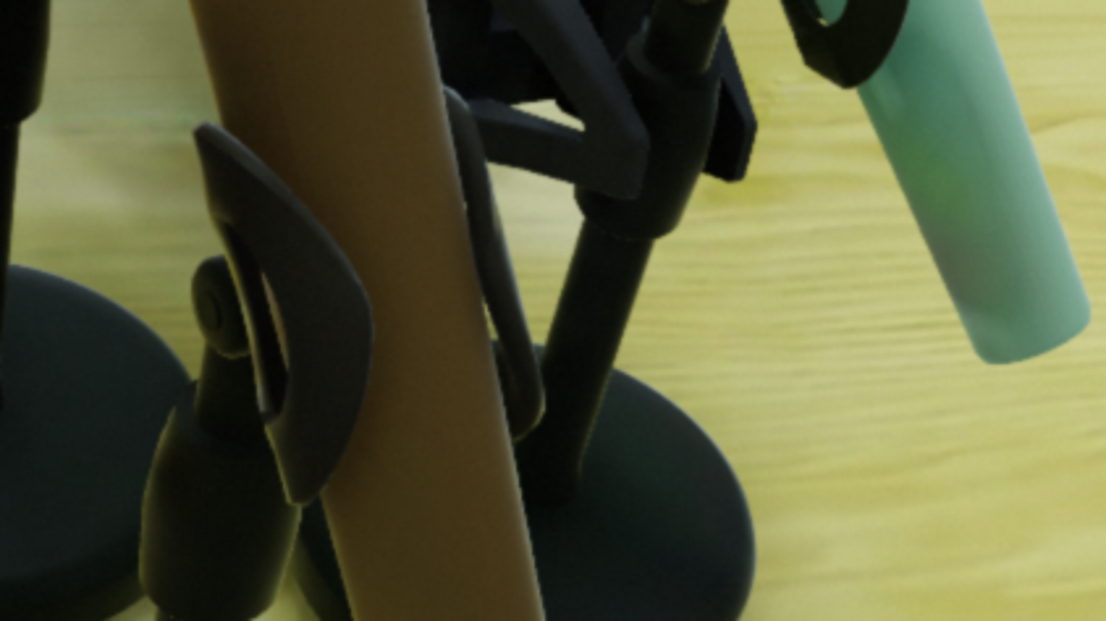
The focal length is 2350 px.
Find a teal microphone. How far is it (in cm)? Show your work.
Location: (947, 184)
Opposite edges: (883, 150), (1018, 102)
Size in the image = sqrt((1018 - 883)^2 + (150 - 102)^2) = 143 px
Physical size ≈ 2.6 cm
Depth = focal length * physical size / size in the image = 2350 * 2.6 / 143 = 42.7 cm
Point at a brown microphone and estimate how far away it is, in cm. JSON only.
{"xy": [467, 614], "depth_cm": 31.2}
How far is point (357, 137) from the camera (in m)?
0.30
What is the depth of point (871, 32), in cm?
41.3
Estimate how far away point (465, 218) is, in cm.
31.9
